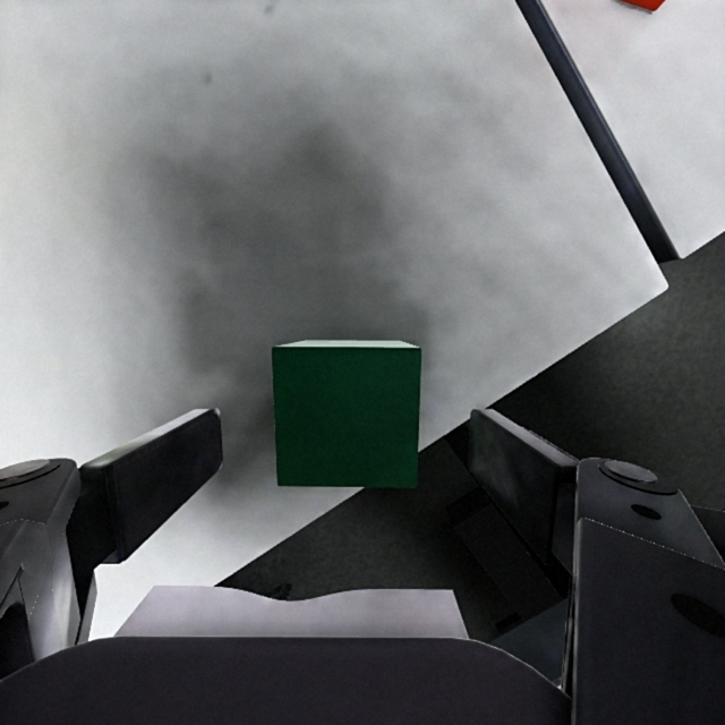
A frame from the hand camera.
Of the two, the spot at (171, 204) and the green cube located at (355, 426), which one is farther back?
1) the green cube located at (355, 426) 2) the spot at (171, 204)
2)
How far would I have to move to get from the spot at (201, 407) to the green cube located at (355, 426) in a straight line?
1) 99 millimeters 2) 198 millimeters 3) 50 millimeters 4) 25 millimeters
1)
what's the real distance the spot at (474, 410) to the spot at (171, 204)
1) 729 millimeters 2) 347 millimeters 3) 165 millimeters
3)
I need the actual distance from the spot at (639, 531) to the spot at (579, 113), not the on-screen one.
1) 370 millimeters 2) 94 millimeters 3) 186 millimeters 4) 47 millimeters
3)
In the actual world, the spot at (335, 557) is how far from the spot at (630, 161)?
1) 2343 millimeters 2) 337 millimeters 3) 1228 millimeters 4) 644 millimeters
3)
Let me know the depth of the spot at (474, 410).
1) 42 millimeters 2) 82 millimeters 3) 162 millimeters
2)
What is the depth value of the spot at (639, 531)?
1) 10 millimeters 2) 30 millimeters 3) 52 millimeters 4) 17 millimeters
2)
